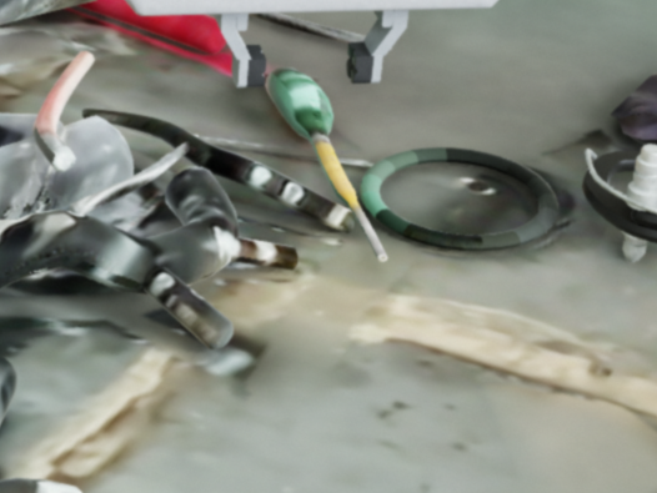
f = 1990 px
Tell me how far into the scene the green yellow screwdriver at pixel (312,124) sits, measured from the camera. Roughly 1.027 m.
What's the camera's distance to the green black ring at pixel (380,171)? Roughly 1.009 m.
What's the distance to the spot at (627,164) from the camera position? Roughly 1.006 m.
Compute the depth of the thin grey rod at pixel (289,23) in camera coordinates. Roughly 1.164 m.
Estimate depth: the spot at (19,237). Roughly 0.841 m.
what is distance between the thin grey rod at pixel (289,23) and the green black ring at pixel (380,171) Roughly 0.187 m.
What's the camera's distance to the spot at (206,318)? Roughly 0.855 m.
